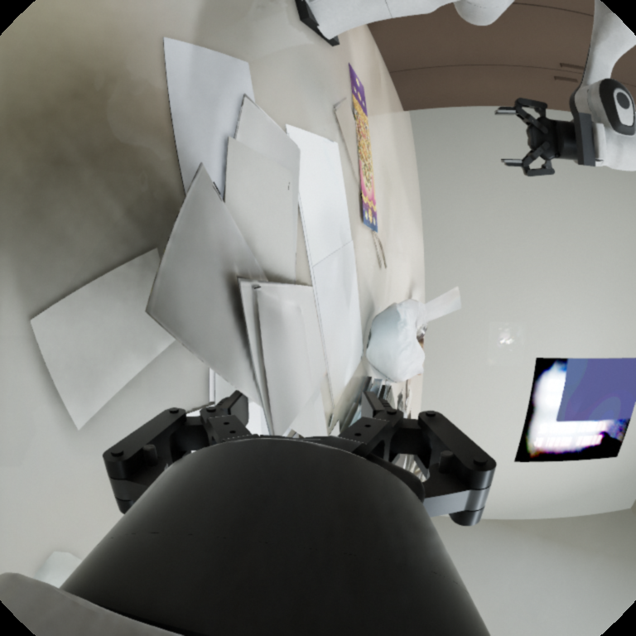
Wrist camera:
The white card sheet at pixel 313,201 and the colourful printed card at pixel 367,198: which one is nearer to the camera?
Answer: Between the white card sheet at pixel 313,201 and the colourful printed card at pixel 367,198, the one that comes first in depth is the white card sheet.
How far does the spot at pixel 328,512 lie from the point of view of this shot? (in inches)
Answer: The spot at pixel 328,512 appears at a camera distance of 1.3 inches.
How far does the camera sit from the spot at pixel 389,426? (in inches)
Answer: The z-distance from the camera to the spot at pixel 389,426 is 4.4 inches.
Along the viewing direction, how far away is the spot at pixel 292,182? (in inches)
Answer: Relative to the camera, the spot at pixel 292,182 sits at a depth of 13.2 inches.
Is the separation between the spot at pixel 349,238 and the camera under 14 inches? (yes/no)
Answer: No
Compute the depth of the spot at pixel 580,146 in camera coordinates. (in inches)
Answer: Judging by eye, the spot at pixel 580,146 is 11.0 inches from the camera.
Guess how far the spot at pixel 378,12 is from the lens. (in inches)
Answer: In camera coordinates, the spot at pixel 378,12 has a depth of 12.7 inches.
please estimate depth for the spot at pixel 11,420
(in inches)
Answer: Along the camera's viewing axis, the spot at pixel 11,420 is 3.4 inches out.
